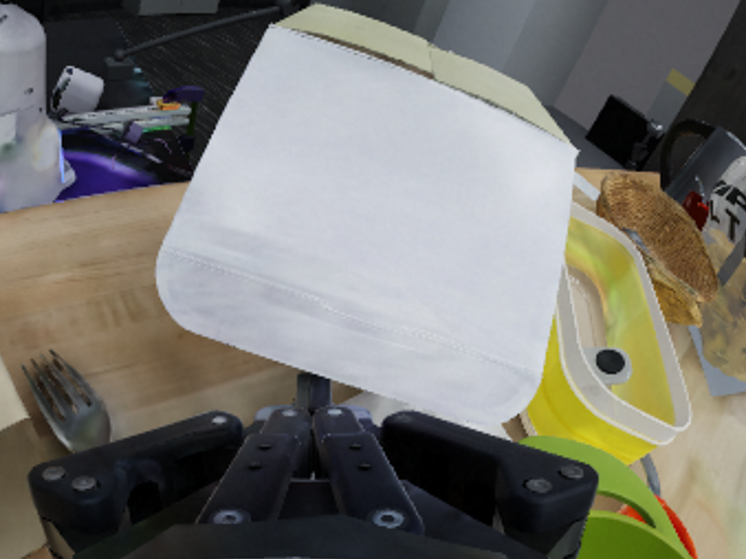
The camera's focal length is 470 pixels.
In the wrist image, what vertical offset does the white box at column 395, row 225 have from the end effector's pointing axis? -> Up by 0.064 m.
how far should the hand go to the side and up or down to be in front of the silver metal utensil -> Left by 0.096 m, down by 0.018 m.
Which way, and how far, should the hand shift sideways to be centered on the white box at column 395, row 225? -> Right by 0.030 m.
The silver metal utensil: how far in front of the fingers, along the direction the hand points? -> Around 0.011 m.
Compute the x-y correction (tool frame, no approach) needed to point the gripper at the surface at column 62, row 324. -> Left by 0.140 m, up by 0.014 m.
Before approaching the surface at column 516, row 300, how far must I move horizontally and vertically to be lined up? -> Right by 0.080 m, up by 0.036 m.
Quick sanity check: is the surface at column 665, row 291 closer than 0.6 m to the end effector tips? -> Yes.
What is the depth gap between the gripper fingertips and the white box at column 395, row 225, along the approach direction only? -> Around 0.011 m.
